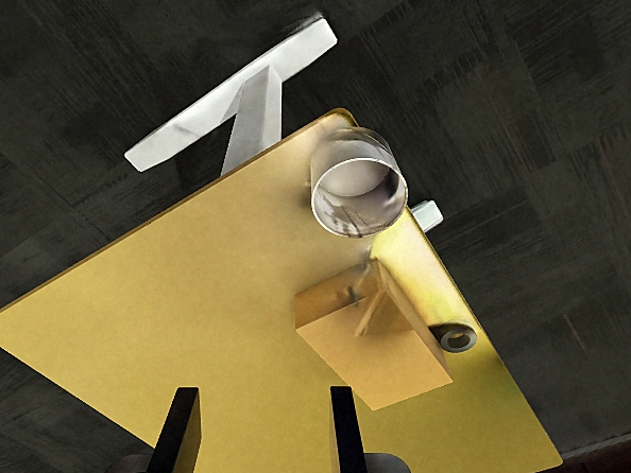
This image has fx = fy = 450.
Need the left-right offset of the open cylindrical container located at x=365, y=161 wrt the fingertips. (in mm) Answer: 94 millimetres right
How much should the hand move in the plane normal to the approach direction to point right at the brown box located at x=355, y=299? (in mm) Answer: 88 millimetres right, 124 millimetres down
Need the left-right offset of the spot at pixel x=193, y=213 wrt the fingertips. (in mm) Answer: 106 millimetres left
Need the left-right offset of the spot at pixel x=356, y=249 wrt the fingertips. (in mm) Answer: 94 millimetres right
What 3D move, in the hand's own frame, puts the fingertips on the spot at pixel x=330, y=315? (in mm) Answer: 59 millimetres right, 147 millimetres down, 365 millimetres forward
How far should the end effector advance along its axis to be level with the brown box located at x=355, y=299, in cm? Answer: roughly 36.2 centimetres
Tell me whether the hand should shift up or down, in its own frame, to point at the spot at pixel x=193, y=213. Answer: down
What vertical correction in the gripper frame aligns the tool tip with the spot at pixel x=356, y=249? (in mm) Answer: 76 millimetres down
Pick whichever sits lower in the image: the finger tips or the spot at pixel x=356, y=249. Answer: the finger tips
